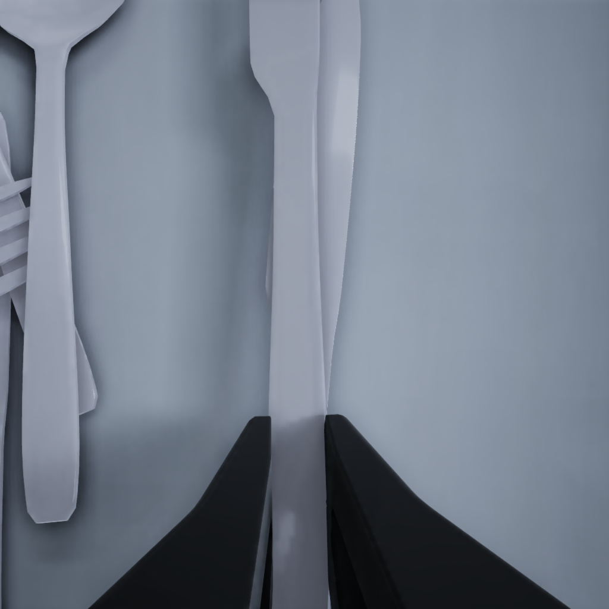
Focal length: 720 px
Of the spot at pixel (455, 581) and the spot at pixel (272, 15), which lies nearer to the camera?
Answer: spot at pixel (455, 581)
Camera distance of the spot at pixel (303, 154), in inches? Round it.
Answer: 5
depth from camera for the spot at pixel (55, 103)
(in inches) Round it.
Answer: 6
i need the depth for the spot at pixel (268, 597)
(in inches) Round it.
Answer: 4
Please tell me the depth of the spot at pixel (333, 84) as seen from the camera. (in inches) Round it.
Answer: 5
